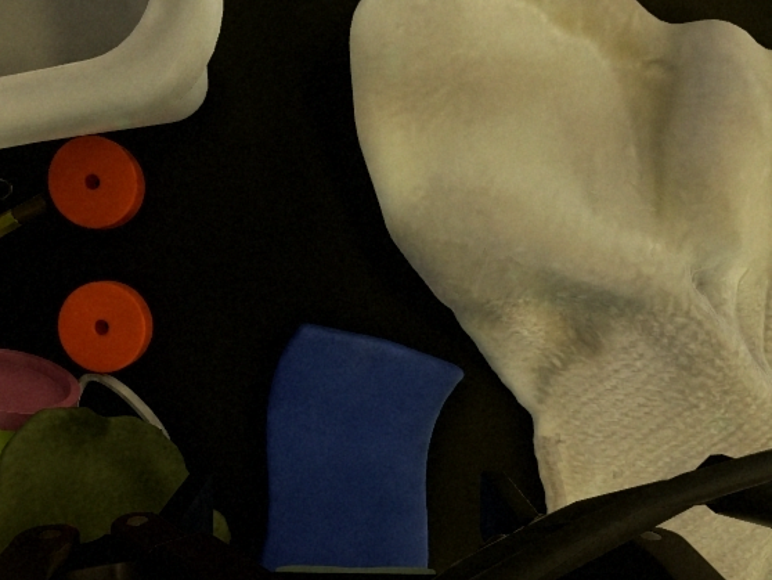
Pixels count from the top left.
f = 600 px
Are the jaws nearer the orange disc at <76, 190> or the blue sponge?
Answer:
Closer one's the blue sponge.
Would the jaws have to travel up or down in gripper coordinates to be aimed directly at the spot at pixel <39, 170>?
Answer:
In the gripper's frame, the vertical direction toward the spot at pixel <39, 170> is up.
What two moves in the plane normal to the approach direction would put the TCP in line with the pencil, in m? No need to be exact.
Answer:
Move the gripper 0.13 meters to the left and 0.09 meters up.
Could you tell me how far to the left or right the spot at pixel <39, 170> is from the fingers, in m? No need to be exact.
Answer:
About 0.12 meters to the left, I think.
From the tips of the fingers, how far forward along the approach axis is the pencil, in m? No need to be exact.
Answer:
Close to 0.04 meters.
